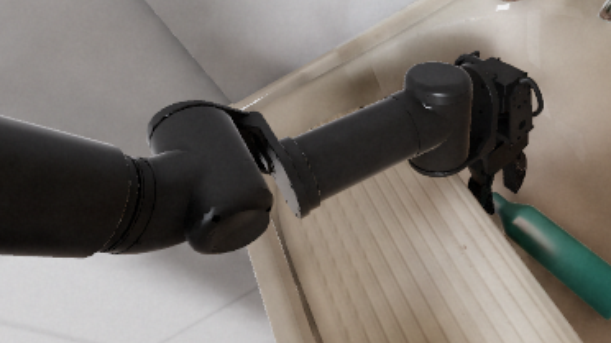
farther one between the spot at pixel 399,148 and the green bottle at 595,289: The green bottle at 595,289.
farther from lens, the spot at pixel 503,276 or the spot at pixel 158,179: The spot at pixel 503,276.
the spot at pixel 76,189 camera distance: 31.1 cm.
depth at the spot at pixel 327,127: 45.2 cm.
measured depth of the spot at pixel 176,40: 60.4 cm.
